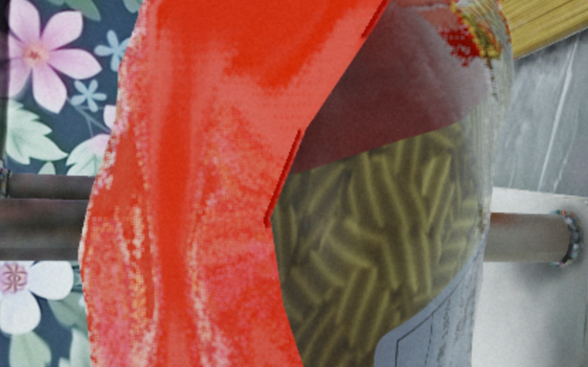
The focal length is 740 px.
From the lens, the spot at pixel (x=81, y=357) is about 62.6 cm away.
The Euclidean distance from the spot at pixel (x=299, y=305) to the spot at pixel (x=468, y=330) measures 6.0 cm.
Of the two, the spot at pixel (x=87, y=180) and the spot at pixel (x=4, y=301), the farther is the spot at pixel (x=4, y=301).
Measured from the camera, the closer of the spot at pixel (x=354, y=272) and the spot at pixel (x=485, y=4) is the spot at pixel (x=354, y=272).
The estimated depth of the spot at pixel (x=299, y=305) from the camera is 8.0 cm.
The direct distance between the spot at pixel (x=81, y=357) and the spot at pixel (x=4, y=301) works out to 7.6 cm.
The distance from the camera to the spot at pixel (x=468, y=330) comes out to 13.1 cm.
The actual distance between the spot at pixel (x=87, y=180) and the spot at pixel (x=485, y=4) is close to 30.0 cm.
